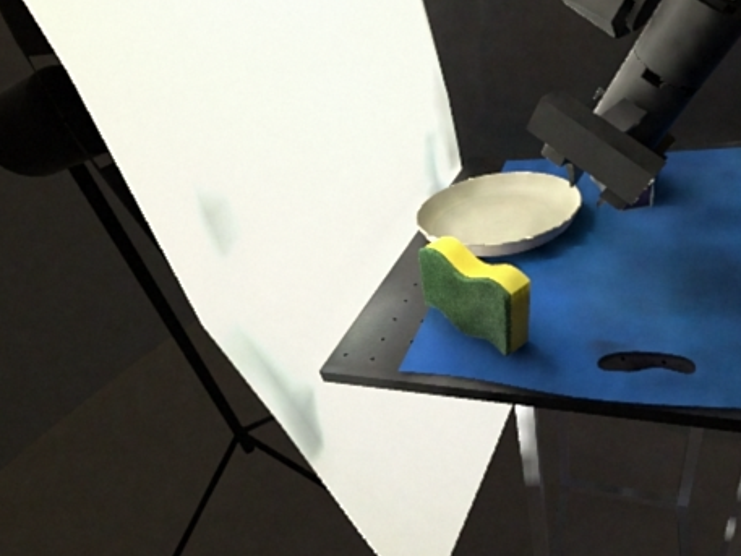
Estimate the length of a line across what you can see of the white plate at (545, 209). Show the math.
Real size ≈ 19.7 cm
Edges: (418, 225), (580, 202)
Apparent size = √((580 − 418)² + (225 − 202)²) = 164 px
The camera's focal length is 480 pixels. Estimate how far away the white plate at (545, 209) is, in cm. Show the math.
Depth = focal length × real size / apparent size = 480 × 19.7 / 164 = 57.7 cm
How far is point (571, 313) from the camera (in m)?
0.426
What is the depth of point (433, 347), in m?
0.420
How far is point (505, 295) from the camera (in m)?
0.355
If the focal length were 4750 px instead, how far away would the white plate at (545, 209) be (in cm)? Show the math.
Depth = focal length × real size / apparent size = 4750 × 19.7 / 164 = 570.6 cm
